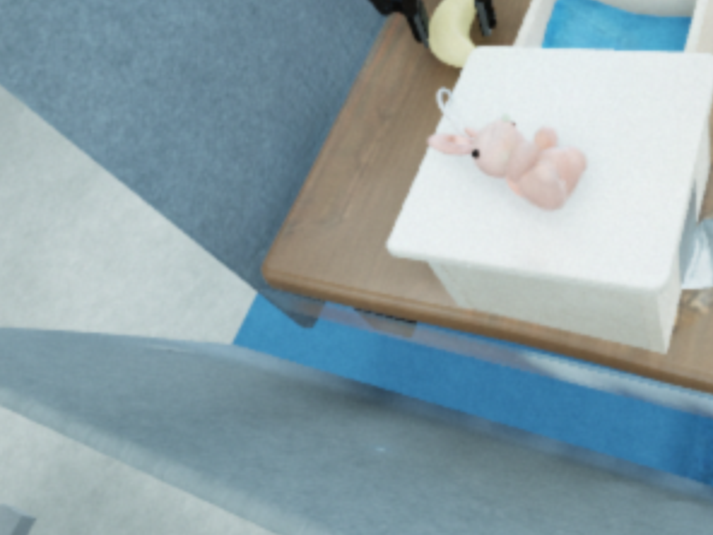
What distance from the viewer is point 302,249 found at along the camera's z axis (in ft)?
1.758

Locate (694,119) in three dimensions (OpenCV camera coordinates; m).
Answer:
(0.175, -0.077, 0.326)

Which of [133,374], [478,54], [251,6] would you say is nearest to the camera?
[478,54]

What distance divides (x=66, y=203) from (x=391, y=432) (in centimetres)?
164.8

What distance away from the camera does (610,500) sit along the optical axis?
34.9 cm

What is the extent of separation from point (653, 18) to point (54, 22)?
381 millimetres

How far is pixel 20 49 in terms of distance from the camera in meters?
0.374

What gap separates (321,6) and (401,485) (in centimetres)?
40.3

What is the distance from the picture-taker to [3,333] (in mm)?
528

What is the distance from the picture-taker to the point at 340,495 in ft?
1.008

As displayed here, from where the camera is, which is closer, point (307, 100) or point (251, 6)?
point (251, 6)

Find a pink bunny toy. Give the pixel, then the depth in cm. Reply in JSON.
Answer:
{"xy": [564, 165], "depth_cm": 32.5}

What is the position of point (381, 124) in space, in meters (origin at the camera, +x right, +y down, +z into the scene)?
(0.024, -0.122, 0.564)

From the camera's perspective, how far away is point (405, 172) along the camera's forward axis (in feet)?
1.731

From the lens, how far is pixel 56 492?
1.413 m

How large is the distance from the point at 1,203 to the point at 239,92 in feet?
5.615

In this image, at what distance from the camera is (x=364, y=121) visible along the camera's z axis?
0.573 m

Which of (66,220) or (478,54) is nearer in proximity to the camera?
(478,54)
